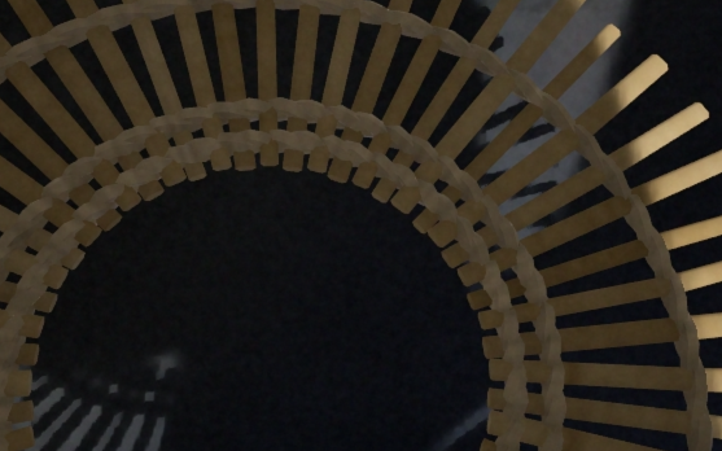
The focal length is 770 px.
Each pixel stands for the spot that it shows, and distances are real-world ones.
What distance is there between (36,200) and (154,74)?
3.9cm

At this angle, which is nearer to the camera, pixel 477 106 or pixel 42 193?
pixel 42 193

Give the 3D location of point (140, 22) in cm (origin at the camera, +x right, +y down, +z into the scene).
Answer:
(-5.1, -4.7, 18.0)

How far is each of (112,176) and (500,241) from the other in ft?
0.275

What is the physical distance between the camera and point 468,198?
0.170 m

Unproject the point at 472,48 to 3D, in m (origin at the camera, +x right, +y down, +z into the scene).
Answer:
(0.027, -0.043, 0.189)

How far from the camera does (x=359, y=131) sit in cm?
17.3

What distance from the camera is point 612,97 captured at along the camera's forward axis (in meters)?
0.192

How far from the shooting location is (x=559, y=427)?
153mm

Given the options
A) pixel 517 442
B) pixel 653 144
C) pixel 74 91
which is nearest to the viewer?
pixel 517 442

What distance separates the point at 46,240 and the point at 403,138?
0.255ft

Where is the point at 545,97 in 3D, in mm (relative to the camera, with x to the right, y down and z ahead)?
(45, -31, 187)

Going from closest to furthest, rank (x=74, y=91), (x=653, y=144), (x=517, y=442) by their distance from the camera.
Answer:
(x=517, y=442) → (x=74, y=91) → (x=653, y=144)

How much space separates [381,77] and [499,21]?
0.125ft

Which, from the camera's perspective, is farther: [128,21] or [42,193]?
[128,21]

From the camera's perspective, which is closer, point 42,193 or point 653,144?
point 42,193

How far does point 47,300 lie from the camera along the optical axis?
14.9 cm

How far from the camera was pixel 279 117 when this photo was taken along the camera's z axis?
0.566 ft

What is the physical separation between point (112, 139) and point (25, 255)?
3.1cm

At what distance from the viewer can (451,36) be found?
18.9 centimetres

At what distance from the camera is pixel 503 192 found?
17.2 cm

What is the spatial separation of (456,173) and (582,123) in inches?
1.50

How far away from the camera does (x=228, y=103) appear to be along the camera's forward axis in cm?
16.9
